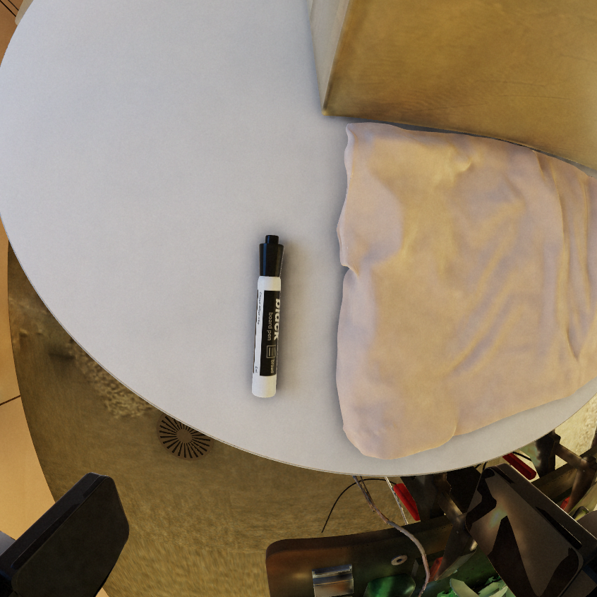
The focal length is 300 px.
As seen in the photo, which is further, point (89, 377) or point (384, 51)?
point (89, 377)

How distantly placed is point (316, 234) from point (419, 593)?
17.58 inches

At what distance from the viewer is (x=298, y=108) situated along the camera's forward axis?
0.224 meters

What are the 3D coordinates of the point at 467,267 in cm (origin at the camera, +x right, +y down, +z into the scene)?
(14.9, -2.6, 23.4)

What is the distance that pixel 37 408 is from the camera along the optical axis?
0.920 meters

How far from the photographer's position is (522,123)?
194 mm

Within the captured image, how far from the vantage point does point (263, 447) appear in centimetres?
23.9

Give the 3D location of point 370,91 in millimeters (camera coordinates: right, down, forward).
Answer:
(56, -154, 183)

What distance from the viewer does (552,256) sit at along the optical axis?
0.764ft

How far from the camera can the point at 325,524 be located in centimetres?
101.2

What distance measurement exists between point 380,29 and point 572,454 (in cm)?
52.9

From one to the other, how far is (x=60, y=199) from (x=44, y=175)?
0.044 metres

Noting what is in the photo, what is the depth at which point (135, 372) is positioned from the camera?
229mm

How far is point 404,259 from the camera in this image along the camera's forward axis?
0.211 metres

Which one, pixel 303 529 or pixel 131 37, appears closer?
pixel 131 37

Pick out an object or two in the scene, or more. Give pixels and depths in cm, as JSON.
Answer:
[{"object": "pink towel", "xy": [461, 315], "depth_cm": 23.9}, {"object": "marker", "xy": [267, 286], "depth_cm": 21.3}, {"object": "long thin cord", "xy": [396, 526], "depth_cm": 23.7}, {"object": "metal angle", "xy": [338, 582], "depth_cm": 22.1}]

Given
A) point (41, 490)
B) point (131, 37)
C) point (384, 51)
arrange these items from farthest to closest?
1. point (41, 490)
2. point (131, 37)
3. point (384, 51)

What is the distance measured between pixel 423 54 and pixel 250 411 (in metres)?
0.292
